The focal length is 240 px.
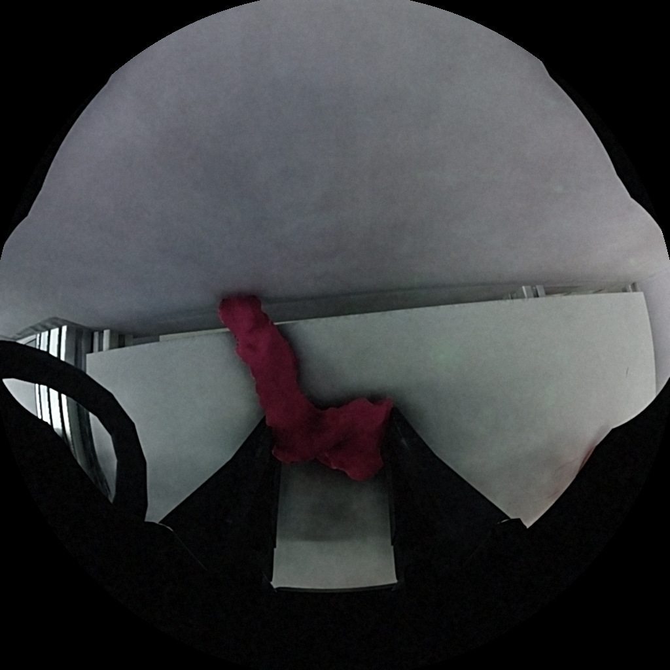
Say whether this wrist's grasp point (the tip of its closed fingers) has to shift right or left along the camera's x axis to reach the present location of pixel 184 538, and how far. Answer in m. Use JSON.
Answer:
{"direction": "left", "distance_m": 0.033}

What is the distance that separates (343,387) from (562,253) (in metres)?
0.145

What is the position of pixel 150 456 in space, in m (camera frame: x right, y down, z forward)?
(-0.111, 0.073, 0.098)

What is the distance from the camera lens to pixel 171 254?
0.063m

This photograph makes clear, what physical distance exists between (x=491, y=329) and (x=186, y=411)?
0.573 ft

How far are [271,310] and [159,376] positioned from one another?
7.9cm

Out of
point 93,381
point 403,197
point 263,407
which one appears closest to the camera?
point 93,381

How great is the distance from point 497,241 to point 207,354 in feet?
0.478

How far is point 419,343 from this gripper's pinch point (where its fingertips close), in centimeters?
5.7

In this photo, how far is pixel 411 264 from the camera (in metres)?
0.098

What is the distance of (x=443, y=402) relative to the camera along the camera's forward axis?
10.8 cm

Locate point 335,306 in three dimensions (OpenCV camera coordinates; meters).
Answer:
(0.001, -0.018, 0.150)

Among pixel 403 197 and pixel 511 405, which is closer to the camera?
pixel 403 197

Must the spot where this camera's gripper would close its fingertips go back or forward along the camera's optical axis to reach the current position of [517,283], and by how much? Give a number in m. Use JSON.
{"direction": "forward", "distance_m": 0.035}

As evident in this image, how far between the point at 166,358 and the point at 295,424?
84 millimetres

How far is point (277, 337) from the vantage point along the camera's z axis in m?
0.103

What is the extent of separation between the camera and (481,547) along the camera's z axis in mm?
9

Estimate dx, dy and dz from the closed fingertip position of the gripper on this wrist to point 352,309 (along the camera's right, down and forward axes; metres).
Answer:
(0.014, -0.056, 0.060)

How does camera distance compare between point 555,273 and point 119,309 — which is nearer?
point 119,309

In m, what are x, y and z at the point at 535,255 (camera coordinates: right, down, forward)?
(0.106, -0.042, 0.088)

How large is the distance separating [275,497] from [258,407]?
4.4 cm

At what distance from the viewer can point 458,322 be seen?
11.5 cm

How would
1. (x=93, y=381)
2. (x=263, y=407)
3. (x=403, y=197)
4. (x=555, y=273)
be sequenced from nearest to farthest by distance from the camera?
(x=93, y=381) < (x=403, y=197) < (x=263, y=407) < (x=555, y=273)

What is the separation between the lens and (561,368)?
0.366ft

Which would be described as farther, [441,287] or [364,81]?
[441,287]

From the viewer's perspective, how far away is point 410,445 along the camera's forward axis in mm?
71

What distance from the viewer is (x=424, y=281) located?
120mm
